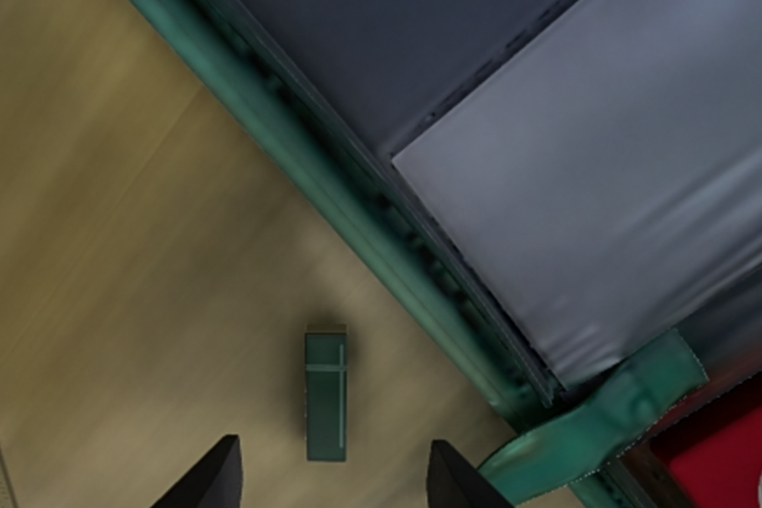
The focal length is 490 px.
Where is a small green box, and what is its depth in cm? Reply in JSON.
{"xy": [317, 352], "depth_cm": 12.8}
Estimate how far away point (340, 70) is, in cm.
9.0
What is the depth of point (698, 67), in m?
0.093
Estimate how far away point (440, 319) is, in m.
0.117
